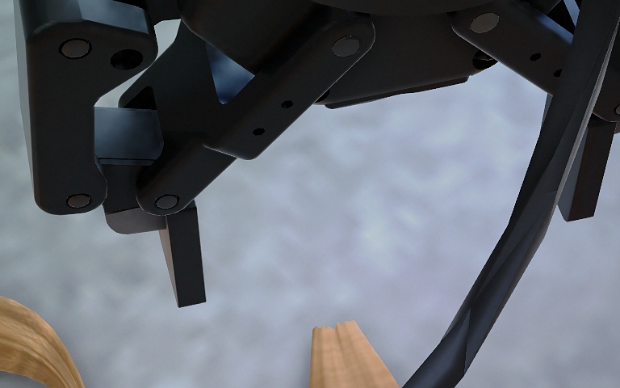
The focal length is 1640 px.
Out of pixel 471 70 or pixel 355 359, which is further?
pixel 355 359

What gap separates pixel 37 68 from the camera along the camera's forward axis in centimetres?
29.3

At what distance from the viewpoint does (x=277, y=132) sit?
12.57 inches

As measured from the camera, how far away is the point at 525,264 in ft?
0.754

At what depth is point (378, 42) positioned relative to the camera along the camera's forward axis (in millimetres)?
315

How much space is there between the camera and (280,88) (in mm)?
309

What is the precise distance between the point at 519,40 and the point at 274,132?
50 mm

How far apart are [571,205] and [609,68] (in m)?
0.051

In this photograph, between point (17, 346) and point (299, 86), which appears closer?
point (299, 86)

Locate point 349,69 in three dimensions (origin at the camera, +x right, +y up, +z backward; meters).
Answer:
(0.008, 0.024, -0.320)

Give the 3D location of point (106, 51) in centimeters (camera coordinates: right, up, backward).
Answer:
(-3.6, 2.5, -29.3)

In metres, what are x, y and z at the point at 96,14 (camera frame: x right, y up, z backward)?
(-0.038, 0.032, -0.290)

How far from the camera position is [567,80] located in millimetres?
243

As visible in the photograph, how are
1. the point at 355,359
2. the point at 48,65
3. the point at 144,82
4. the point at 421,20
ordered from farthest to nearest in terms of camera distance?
the point at 355,359 > the point at 144,82 > the point at 421,20 > the point at 48,65

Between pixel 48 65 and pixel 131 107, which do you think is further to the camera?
pixel 131 107

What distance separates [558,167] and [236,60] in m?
0.093

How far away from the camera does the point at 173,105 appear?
1.086 ft

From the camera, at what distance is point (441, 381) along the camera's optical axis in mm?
215

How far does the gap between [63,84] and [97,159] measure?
0.096 ft

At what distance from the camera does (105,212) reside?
0.342 metres

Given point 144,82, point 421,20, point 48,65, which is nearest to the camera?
point 48,65
